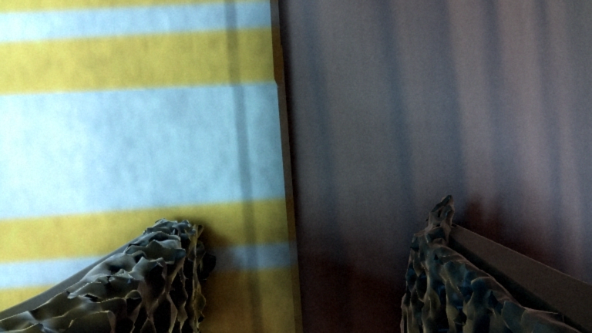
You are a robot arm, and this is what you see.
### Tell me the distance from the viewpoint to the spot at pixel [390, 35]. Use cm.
10 cm.

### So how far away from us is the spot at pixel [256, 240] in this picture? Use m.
0.10 m.

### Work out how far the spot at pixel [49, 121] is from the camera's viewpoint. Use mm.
96 mm.

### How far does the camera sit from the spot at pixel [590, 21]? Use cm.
10 cm.

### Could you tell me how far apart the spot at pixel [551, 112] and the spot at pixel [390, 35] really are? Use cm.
3 cm.

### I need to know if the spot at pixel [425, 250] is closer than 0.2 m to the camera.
Yep.

